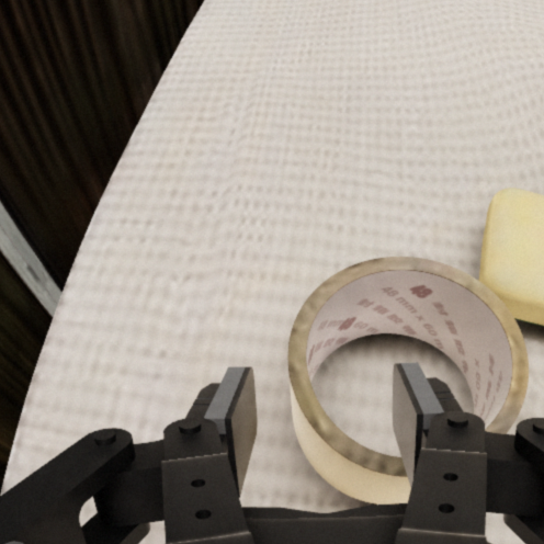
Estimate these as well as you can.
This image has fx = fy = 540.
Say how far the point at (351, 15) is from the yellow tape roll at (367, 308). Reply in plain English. The vector from the point at (351, 15) to the yellow tape roll at (367, 308) has a length of 31.0 centimetres.
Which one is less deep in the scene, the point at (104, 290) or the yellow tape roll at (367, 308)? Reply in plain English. Between the yellow tape roll at (367, 308) and the point at (104, 290), the nearer to the camera turns out to be the yellow tape roll at (367, 308).
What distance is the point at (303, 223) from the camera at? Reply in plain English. In camera coordinates, the point at (303, 223) has a depth of 29.7 centimetres.
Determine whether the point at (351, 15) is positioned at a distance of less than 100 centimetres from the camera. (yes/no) Yes
